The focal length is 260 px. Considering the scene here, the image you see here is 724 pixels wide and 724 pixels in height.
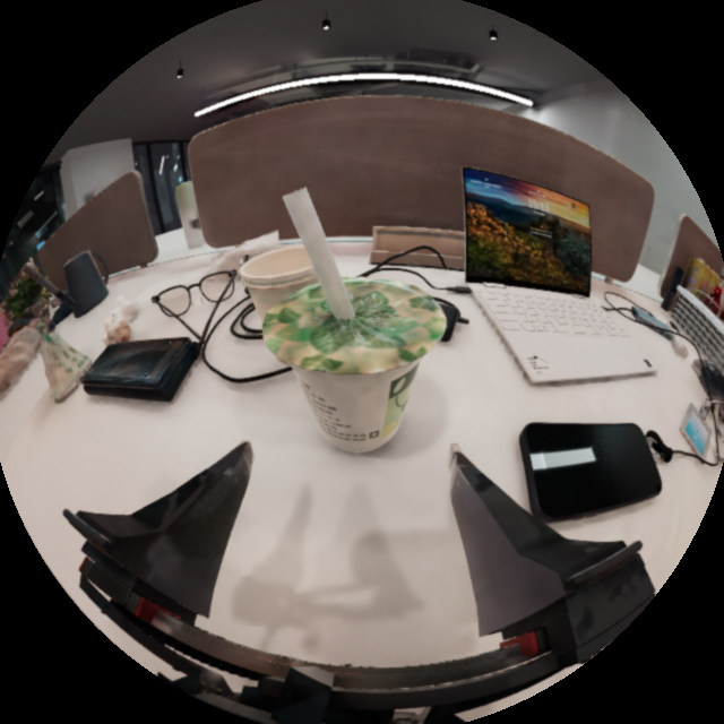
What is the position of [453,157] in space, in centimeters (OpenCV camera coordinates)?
(18.4, -41.2, 38.6)

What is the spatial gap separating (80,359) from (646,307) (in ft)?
4.146

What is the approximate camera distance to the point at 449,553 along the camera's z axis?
0.116 meters

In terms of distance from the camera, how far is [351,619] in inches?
3.52

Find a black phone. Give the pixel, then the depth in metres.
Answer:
[565,451], 0.147 metres

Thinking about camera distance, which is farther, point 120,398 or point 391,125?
point 391,125

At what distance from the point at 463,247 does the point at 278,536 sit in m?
0.553

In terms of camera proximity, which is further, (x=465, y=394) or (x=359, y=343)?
(x=465, y=394)

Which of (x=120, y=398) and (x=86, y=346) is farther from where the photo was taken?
(x=86, y=346)

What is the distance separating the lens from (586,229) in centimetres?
32.0

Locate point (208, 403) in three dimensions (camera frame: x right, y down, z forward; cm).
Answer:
(-13.9, 3.7, 20.5)

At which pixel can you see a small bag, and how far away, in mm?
[76, 367], 215 mm

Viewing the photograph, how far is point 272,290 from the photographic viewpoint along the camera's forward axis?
178 mm

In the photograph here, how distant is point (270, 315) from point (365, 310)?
5.0 cm

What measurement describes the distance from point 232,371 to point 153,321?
9.62 inches

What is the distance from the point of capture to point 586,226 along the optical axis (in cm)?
31.9

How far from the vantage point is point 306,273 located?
17.9cm

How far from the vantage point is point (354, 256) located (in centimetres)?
47.4

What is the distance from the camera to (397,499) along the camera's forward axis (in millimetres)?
146

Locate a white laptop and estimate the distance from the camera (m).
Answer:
(529, 267), 0.353 m
